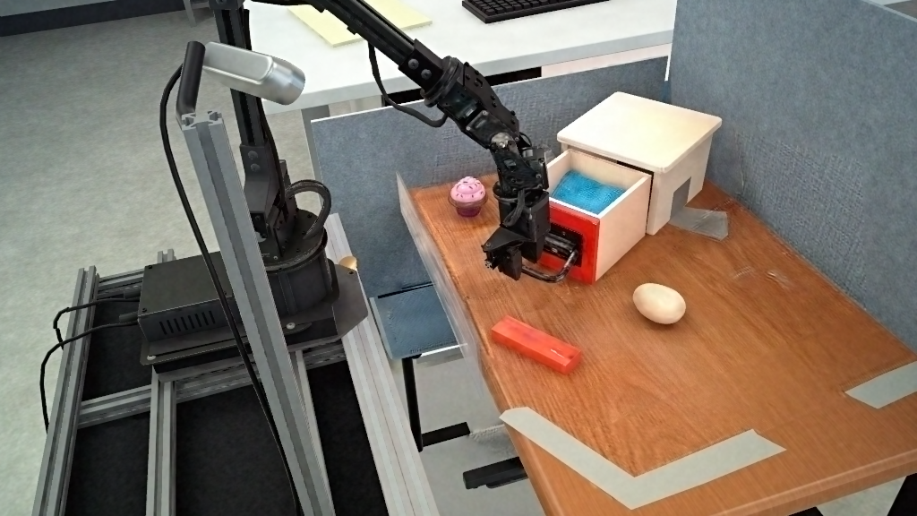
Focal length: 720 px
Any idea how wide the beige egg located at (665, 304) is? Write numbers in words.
thirty-nine millimetres
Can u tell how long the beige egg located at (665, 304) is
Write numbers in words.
fifty-five millimetres
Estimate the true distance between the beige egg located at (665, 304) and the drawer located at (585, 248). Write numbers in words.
one hundred nine millimetres
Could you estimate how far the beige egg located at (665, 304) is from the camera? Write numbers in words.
seven hundred forty-two millimetres
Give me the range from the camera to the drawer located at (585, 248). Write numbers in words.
seven hundred ninety-nine millimetres
